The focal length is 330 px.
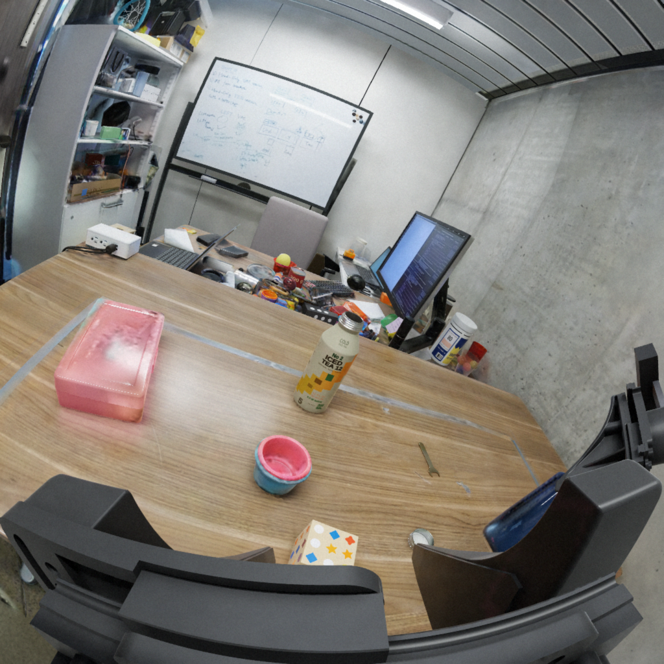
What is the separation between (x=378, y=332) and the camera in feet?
4.37

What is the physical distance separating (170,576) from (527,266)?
5.074ft

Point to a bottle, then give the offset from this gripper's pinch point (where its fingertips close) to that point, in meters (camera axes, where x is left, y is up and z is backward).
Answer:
(327, 364), offset (0.012, 0.053, -0.382)

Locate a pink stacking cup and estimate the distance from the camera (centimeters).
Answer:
(288, 455), 42.6 centimeters

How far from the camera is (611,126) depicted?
846 millimetres

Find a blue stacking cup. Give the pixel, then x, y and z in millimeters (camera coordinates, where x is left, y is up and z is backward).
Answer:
[271, 484], at (74, -187, -373)

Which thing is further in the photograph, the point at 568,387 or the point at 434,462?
the point at 568,387

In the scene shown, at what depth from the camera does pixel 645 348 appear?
0.25m

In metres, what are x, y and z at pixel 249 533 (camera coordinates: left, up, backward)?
(0.095, -0.233, -0.326)

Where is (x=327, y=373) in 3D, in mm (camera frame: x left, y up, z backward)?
(8, -65, -517)

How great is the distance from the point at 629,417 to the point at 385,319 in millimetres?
1131

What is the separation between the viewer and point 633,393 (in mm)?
232

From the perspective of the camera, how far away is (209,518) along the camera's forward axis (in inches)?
12.61

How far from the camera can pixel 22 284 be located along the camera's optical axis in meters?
0.45

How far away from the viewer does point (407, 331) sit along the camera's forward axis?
0.98 metres

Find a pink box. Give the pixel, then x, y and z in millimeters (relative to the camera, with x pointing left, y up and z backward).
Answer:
(115,371), at (280, -52, -363)

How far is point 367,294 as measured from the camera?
1.78 metres

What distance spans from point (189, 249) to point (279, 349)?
0.81 meters

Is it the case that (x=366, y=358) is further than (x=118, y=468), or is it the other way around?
(x=366, y=358)

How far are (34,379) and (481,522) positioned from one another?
2.454ft
